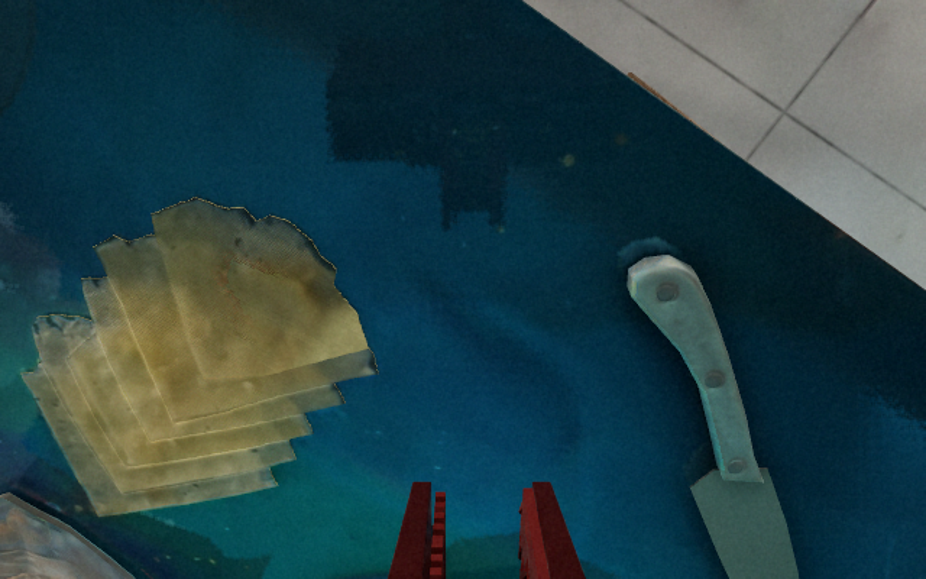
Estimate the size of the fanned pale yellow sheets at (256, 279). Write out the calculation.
Real span ≈ 6.0 cm
Opposite edges: (233, 207), (287, 370)
Span in pixels = sqrt((287 - 233)^2 + (370 - 207)^2) = 172 px
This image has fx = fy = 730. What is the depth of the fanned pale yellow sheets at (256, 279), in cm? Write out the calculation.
Depth = focal length * real span / span in pixels = 730 * 6.0 / 172 = 25.5 cm
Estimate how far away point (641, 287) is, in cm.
22.8
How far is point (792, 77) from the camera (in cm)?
94.8
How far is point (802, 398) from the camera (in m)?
0.261
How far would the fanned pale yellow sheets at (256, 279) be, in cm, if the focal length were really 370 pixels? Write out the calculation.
Depth = focal length * real span / span in pixels = 370 * 6.0 / 172 = 12.9 cm
